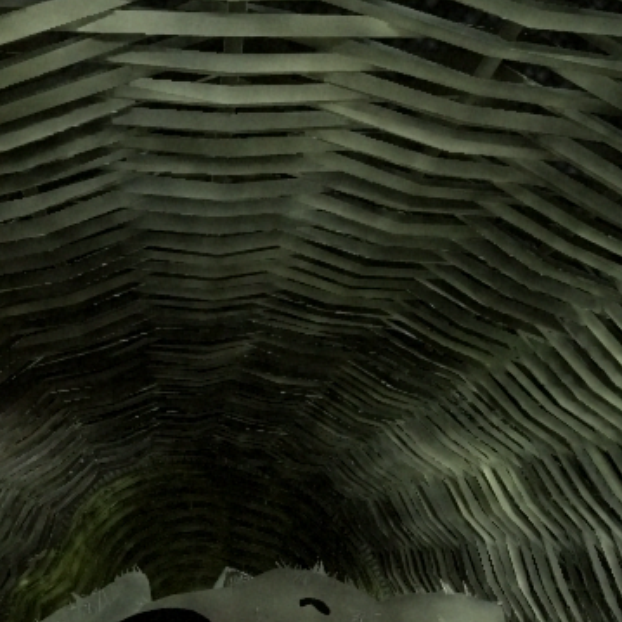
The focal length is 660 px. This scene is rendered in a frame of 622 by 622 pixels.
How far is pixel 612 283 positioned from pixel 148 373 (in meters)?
0.129

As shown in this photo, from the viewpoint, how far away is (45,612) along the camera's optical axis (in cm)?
26.1

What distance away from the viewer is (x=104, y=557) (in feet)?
0.894

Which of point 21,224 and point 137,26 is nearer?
point 137,26

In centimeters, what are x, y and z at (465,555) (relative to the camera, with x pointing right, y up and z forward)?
(5.6, -9.0, 23.7)

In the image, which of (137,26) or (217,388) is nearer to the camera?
(137,26)

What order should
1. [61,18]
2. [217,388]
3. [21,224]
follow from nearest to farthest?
[61,18]
[21,224]
[217,388]

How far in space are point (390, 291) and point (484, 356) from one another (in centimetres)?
3.0

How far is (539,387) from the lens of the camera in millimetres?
162

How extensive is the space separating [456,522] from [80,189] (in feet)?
0.594

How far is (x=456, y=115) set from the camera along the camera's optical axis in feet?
0.337

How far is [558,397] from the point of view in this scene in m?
0.157

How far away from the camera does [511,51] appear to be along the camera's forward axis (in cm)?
9.3

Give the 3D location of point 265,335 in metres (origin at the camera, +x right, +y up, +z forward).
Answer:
(-0.013, -0.007, 0.183)

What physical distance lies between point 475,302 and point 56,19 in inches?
3.95

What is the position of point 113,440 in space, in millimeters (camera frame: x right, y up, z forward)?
(-77, -50, 245)

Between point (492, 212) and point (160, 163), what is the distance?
0.059 m

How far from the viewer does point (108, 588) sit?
10.8 cm

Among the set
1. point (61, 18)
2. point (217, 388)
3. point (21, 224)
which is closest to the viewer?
point (61, 18)

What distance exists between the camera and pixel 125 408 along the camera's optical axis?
0.723 ft

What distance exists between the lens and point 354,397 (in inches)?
8.32

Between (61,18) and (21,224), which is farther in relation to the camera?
(21,224)

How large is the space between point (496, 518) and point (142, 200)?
0.157 m
